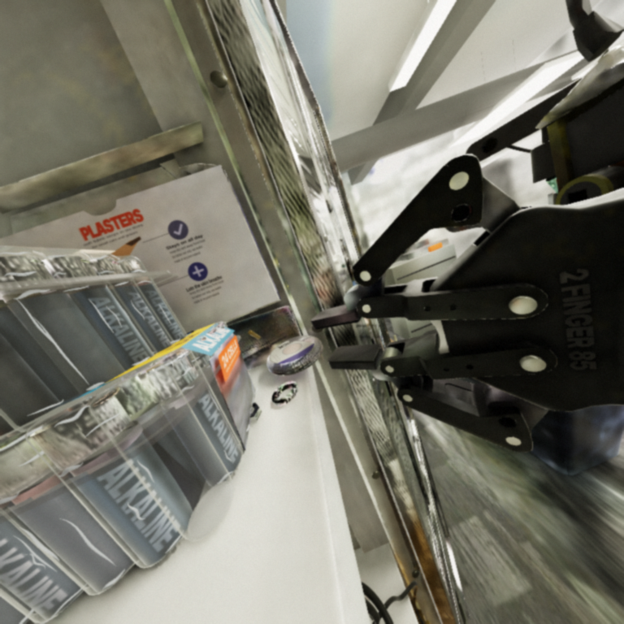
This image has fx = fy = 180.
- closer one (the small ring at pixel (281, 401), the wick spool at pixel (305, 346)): the small ring
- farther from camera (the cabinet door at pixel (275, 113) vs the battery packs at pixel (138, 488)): the cabinet door
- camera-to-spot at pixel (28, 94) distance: 13 cm
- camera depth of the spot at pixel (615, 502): 81 cm
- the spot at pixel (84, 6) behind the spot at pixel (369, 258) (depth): 3 cm
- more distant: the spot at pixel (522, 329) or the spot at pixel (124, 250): the spot at pixel (124, 250)
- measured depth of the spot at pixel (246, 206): 15 cm
